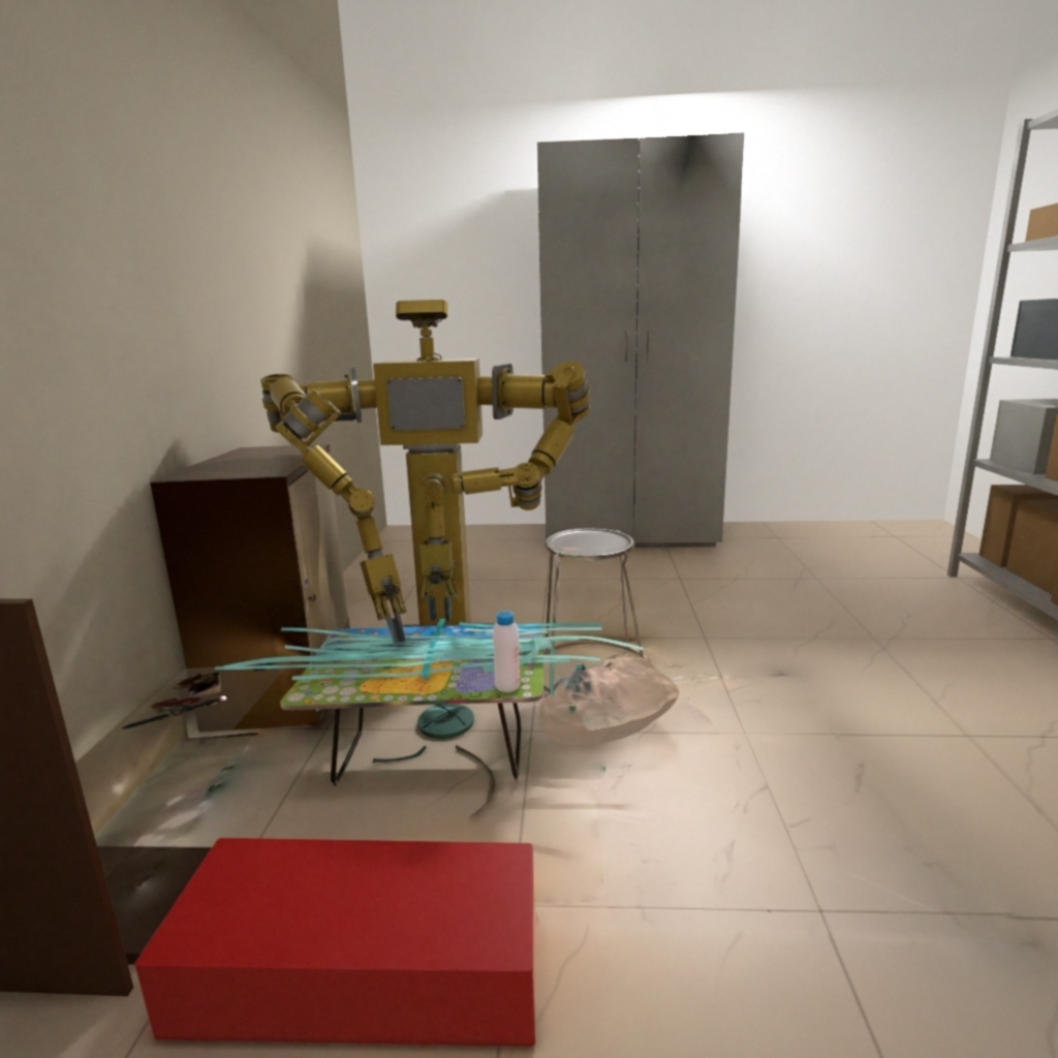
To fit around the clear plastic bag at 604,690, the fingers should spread 0.21 meters.
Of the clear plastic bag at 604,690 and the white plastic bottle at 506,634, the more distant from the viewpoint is the clear plastic bag.
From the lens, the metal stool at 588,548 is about 2.09 meters away.
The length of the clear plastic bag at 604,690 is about 0.40 meters.
